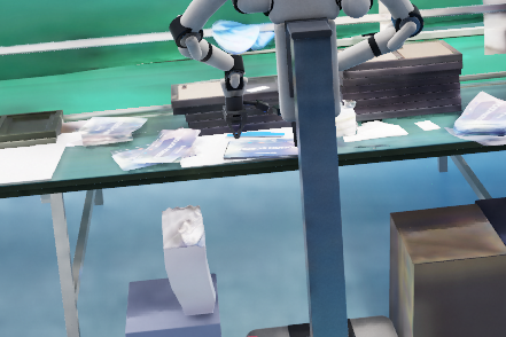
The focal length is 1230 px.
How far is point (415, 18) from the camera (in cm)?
360.5
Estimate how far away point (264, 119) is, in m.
4.036
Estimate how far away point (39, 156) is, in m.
3.911
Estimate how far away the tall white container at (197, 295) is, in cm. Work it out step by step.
Physical size ≈ 33.0 cm
Edges: (177, 206), (196, 313)
Size in the image = √((196 - 177)² + (313 - 206)²) = 109 px
Distance = focal length · physical size / size in the image = 1230 · 33.0 / 109 = 372.4 cm
